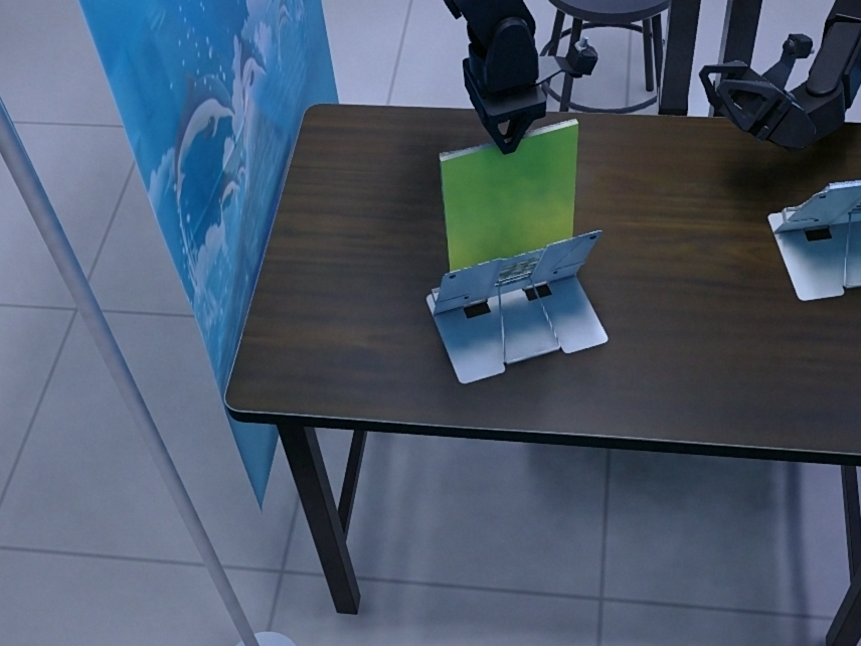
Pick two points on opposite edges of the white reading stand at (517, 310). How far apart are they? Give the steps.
Physical span ≈ 20.8 cm
Opposite edges: (439, 333), (584, 291)
Span in the image = √((584 - 439)² + (333 - 291)²) = 151 px
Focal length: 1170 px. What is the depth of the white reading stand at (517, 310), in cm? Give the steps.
Distance from the camera = focal length × physical span / span in the image = 1170 × 20.8 / 151 = 161.2 cm
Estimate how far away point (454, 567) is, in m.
2.20
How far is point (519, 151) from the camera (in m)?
1.36
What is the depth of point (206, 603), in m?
2.19
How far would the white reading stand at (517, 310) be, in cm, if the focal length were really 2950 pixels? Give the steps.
Distance from the camera = focal length × physical span / span in the image = 2950 × 20.8 / 151 = 406.4 cm
